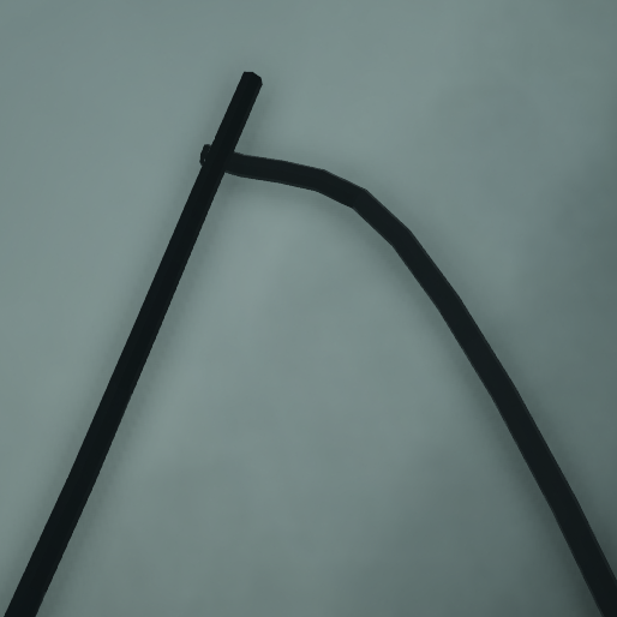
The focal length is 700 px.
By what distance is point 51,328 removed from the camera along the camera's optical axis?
160 mm

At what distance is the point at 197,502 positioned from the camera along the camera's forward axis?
0.15 metres

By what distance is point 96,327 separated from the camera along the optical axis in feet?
0.53

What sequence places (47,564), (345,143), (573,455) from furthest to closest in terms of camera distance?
(345,143) → (573,455) → (47,564)

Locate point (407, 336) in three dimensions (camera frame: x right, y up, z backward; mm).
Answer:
(23, -6, -163)

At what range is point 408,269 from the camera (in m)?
0.17

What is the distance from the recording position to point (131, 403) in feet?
0.51

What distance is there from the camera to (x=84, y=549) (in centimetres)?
14.6

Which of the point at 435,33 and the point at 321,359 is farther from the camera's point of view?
the point at 435,33

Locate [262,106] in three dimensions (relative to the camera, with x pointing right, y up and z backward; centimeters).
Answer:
(-1.2, 5.2, -18.0)

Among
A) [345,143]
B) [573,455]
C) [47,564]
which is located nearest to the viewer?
[47,564]

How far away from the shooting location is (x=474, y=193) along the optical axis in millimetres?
175

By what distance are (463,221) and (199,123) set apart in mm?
71

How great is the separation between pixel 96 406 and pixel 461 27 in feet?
0.45

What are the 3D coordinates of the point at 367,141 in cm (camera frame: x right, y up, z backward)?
(1.5, 4.3, -17.8)

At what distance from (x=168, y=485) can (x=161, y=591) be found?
21 millimetres

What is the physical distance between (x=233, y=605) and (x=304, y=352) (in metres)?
0.06

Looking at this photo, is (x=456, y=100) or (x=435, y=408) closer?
(x=435, y=408)

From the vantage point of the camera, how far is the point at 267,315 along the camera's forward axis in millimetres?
163

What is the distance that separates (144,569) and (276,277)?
0.07 meters

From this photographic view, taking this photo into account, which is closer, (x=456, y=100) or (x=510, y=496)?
(x=510, y=496)

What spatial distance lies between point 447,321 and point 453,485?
3.6cm

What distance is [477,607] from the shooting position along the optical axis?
0.15 metres
